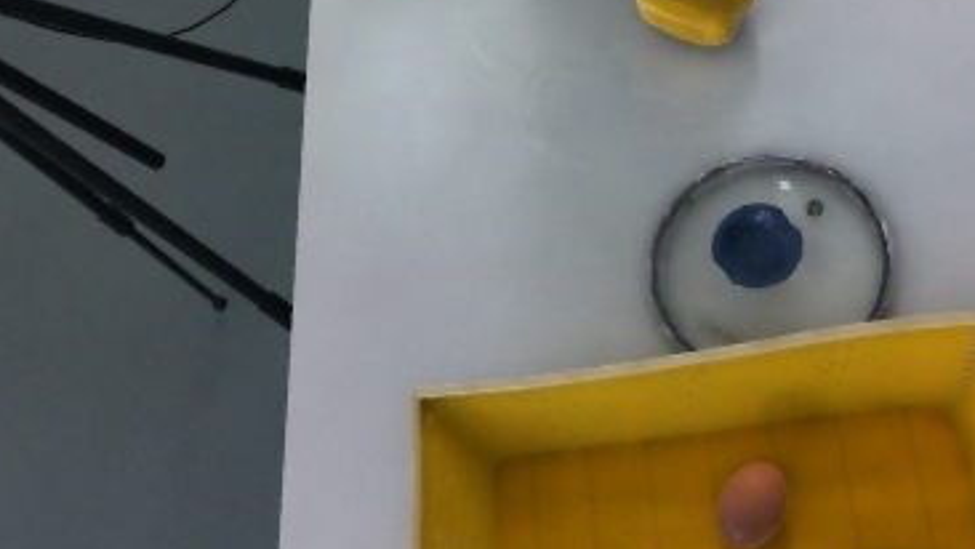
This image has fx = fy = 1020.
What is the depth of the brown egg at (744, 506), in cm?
63.8
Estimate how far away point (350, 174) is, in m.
0.913
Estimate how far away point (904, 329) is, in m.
0.636
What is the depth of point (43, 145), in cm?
104.3
